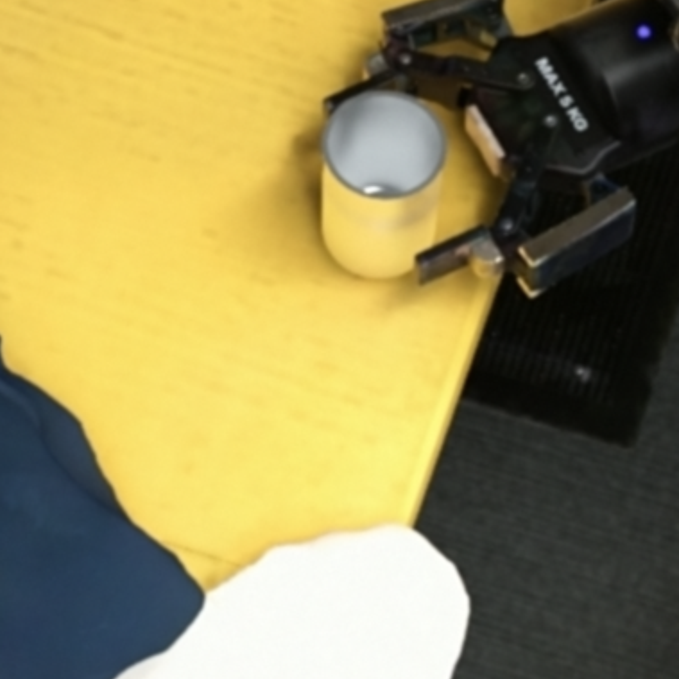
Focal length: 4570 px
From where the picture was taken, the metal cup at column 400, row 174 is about 2.17m away.
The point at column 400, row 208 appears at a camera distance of 2.10m.
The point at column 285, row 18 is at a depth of 2.23m.
